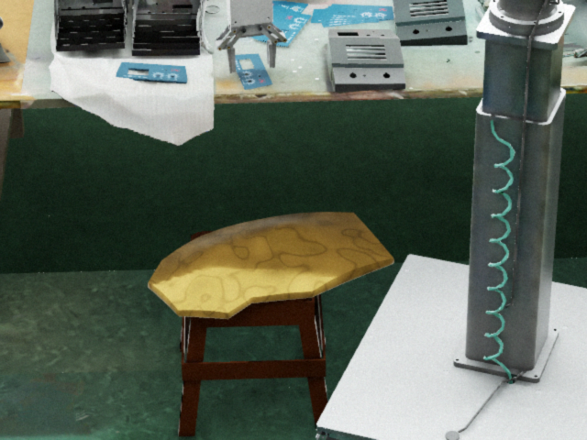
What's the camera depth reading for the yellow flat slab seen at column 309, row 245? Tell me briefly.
Close to 4.55 m.

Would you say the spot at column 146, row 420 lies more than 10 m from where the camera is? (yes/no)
no

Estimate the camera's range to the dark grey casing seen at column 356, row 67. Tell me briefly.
Looks like 4.40 m.

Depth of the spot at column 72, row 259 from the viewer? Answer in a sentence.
The spot at column 72, row 259 sits about 5.20 m away.

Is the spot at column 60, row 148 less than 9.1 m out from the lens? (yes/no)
yes

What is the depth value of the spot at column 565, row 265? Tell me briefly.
Estimated at 5.17 m.

